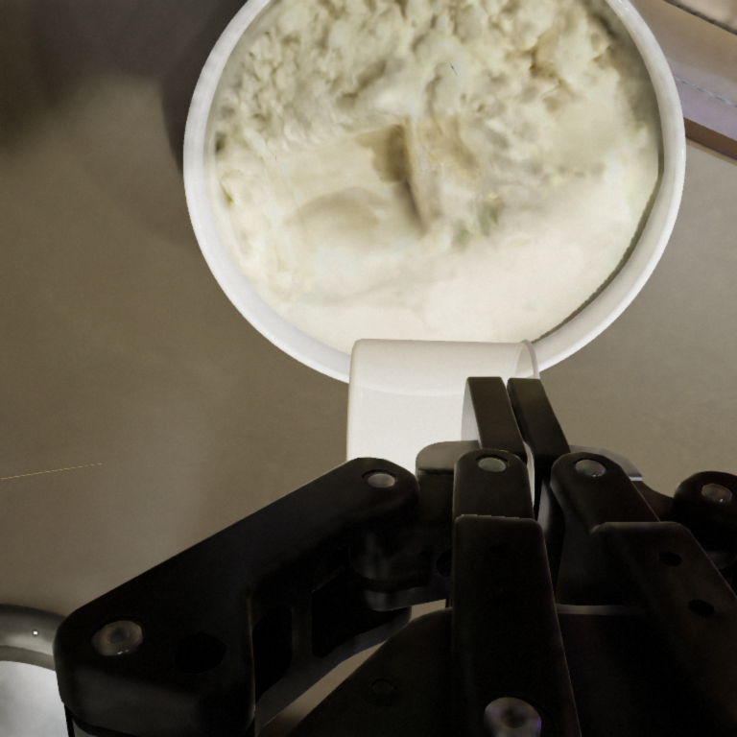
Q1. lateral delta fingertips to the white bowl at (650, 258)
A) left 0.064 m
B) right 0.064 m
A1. B)

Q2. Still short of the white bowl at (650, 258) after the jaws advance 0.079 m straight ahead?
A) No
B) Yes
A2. B)

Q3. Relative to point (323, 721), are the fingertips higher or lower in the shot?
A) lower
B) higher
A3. B)

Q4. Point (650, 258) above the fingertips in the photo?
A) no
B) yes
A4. B)

